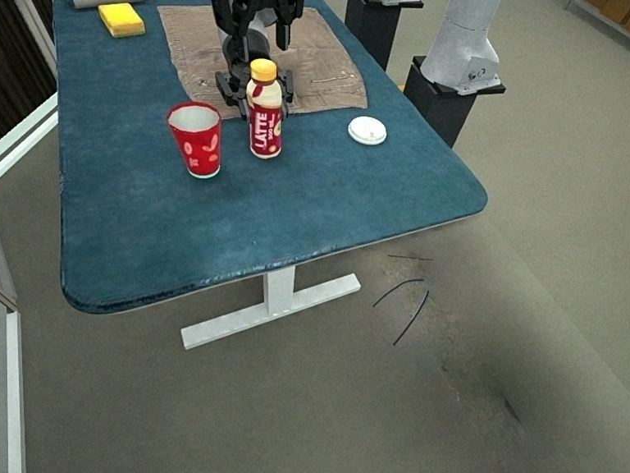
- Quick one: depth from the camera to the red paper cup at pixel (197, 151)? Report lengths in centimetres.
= 60.1
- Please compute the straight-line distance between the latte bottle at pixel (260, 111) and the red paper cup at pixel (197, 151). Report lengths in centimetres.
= 12.0
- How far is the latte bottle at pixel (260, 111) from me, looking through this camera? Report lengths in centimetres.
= 62.0
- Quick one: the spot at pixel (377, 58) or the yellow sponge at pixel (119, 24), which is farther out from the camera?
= spot at pixel (377, 58)
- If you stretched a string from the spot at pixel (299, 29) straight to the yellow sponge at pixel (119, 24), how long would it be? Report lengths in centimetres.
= 42.6
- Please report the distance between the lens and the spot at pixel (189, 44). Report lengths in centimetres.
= 89.8
